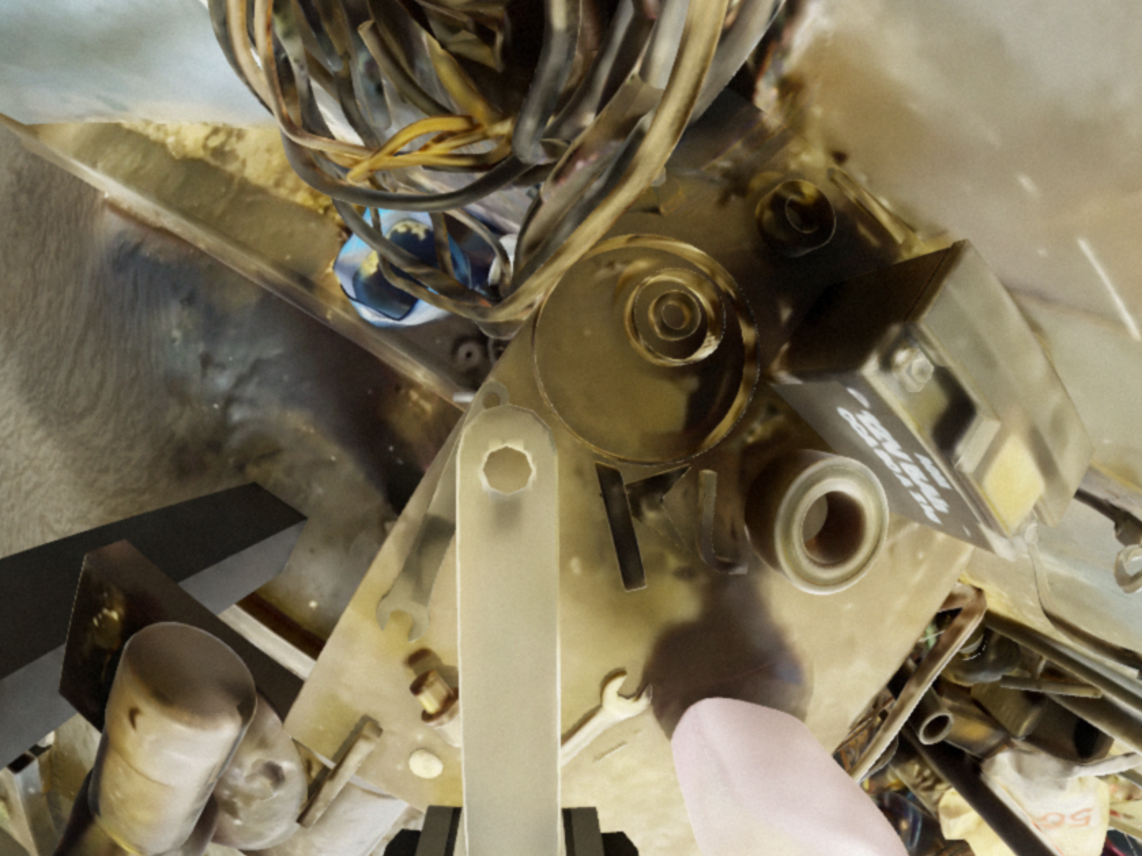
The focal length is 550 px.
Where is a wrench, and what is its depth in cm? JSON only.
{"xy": [577, 738], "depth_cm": 27.8}
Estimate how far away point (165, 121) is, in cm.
67.4
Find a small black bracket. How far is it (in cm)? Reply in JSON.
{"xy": [636, 504], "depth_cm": 25.1}
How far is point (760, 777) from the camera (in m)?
0.204
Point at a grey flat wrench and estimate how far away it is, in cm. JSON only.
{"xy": [501, 847], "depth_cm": 9.7}
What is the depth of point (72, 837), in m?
0.196
